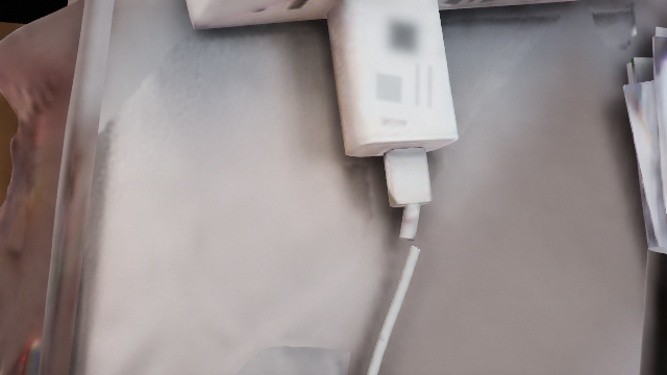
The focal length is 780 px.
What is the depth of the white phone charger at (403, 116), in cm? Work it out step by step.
True size ≈ 4.1 cm
Opposite edges: (342, 125), (454, 109)
Apparent size = √((454 - 342)² + (125 - 109)²) = 113 px
Distance = focal length · true size / apparent size = 780 · 4.1 / 113 = 28.3 cm
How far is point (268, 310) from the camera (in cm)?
26.4
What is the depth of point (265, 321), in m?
0.26
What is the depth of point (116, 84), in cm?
25.9
